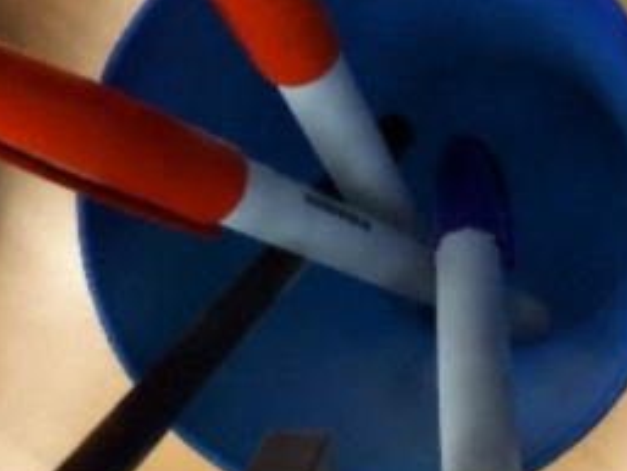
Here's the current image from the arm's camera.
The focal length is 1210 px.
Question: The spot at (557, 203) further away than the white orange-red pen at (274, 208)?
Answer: Yep.

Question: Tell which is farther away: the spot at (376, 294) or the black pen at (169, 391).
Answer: The spot at (376, 294).

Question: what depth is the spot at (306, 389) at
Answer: Approximately 7.7 inches.

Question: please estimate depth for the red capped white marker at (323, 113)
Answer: Approximately 6.9 inches.

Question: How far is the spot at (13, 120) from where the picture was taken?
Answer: Approximately 5.8 inches.

